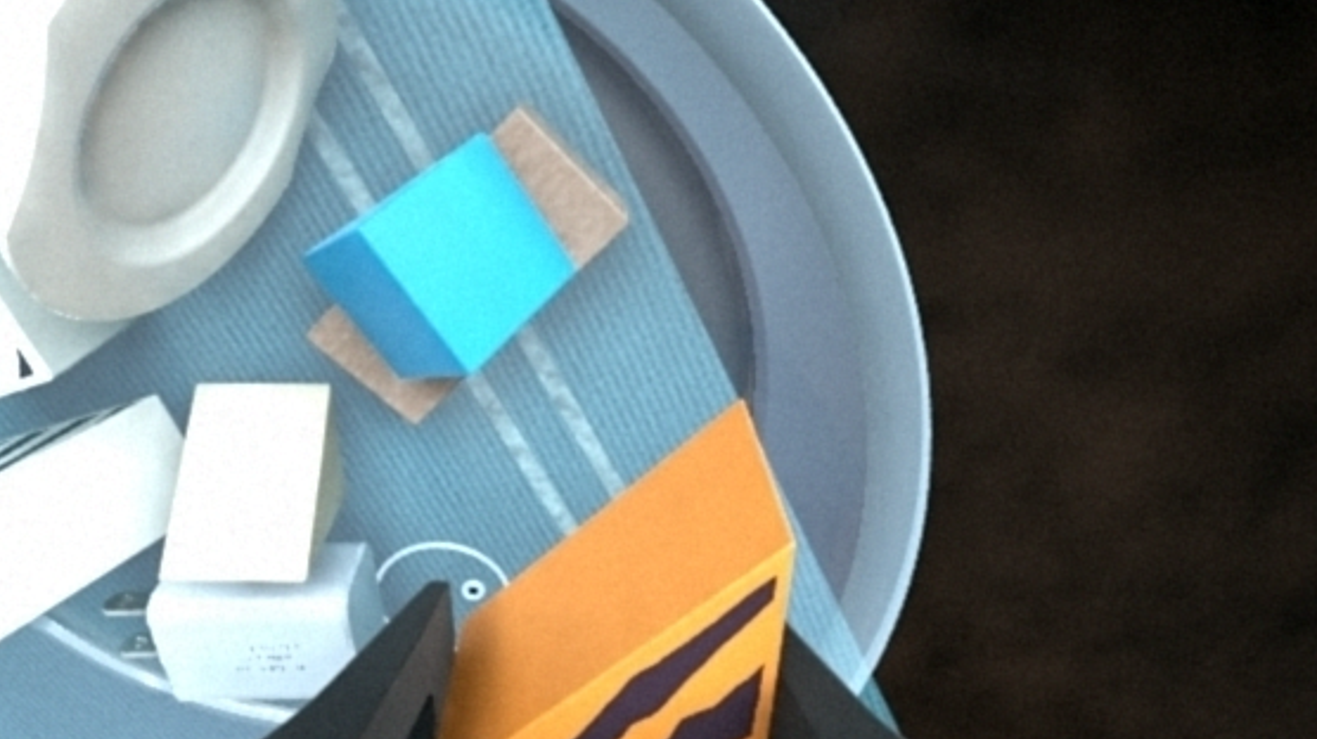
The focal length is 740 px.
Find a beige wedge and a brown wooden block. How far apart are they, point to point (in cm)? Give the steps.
Beige wedge: pixel (240, 519), depth ≈ 14.8 cm
Brown wooden block: pixel (590, 221), depth ≈ 12.8 cm
Gap in the image plane ≈ 8.9 cm
Depth gap = 14.8 - 12.8 = 2.0 cm
Total distance = √(gap in the image plane² + depth gap²) = √(8.9² + 2.0²) = 9.1 cm
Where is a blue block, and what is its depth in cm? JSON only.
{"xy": [403, 278], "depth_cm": 11.2}
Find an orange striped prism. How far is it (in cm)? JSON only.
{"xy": [699, 600], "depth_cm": 7.7}
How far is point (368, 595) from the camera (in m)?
0.171
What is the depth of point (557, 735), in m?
0.085
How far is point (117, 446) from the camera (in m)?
0.155
